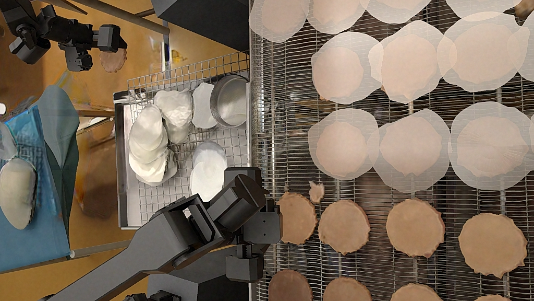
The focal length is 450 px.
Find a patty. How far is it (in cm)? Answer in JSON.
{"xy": [295, 217], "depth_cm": 83.6}
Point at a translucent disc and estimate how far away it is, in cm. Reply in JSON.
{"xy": [480, 57], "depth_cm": 69.1}
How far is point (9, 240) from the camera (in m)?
1.94
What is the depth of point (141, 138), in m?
1.36
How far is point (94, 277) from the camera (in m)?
0.58
